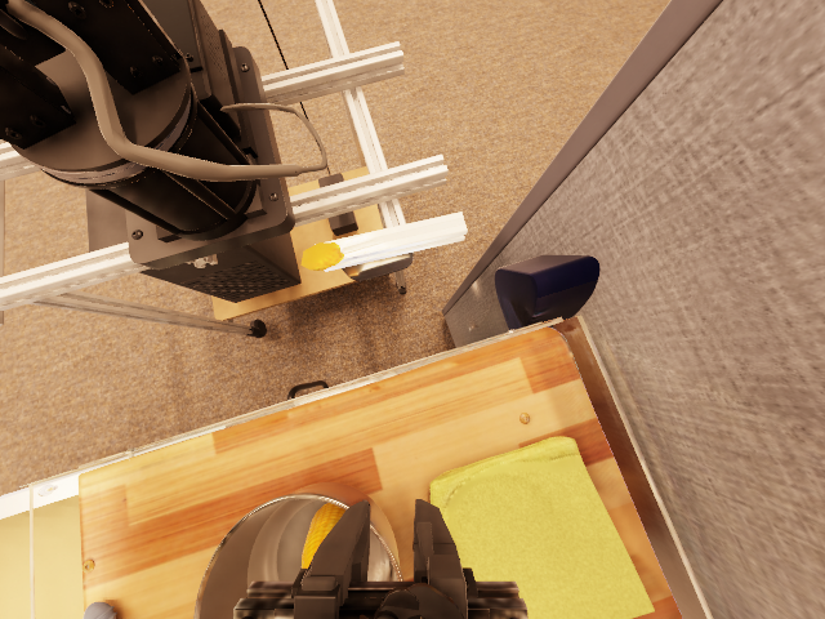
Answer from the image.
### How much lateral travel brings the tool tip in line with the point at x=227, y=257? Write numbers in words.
Eleven inches left.

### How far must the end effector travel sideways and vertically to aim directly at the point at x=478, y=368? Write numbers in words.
Two inches right; three inches up.

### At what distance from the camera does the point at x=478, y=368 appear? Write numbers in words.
Eight inches.

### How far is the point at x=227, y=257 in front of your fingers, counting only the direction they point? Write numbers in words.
Ten inches.

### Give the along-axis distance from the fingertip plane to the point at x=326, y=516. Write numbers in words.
Two inches.

